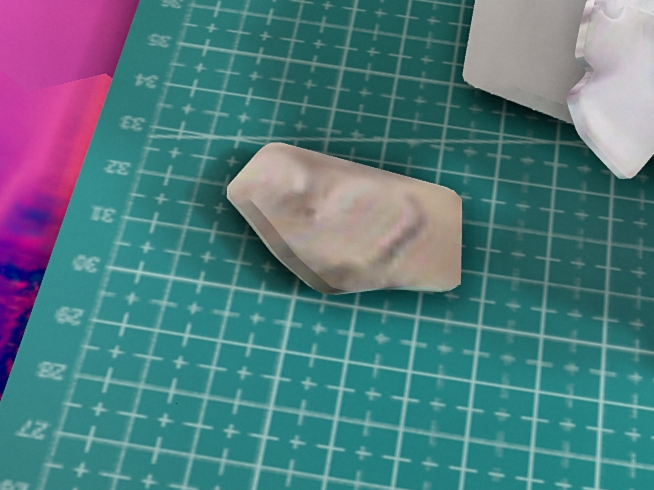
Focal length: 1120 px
What would the beige scrap at (x=394, y=228) measure tip to tip?
A. 1.5in B. 3.1in C. 0.8in

A.

How far does the camera sit from the beige scrap at (x=394, y=228)?
A. 4.6in B. 6.9in

B.

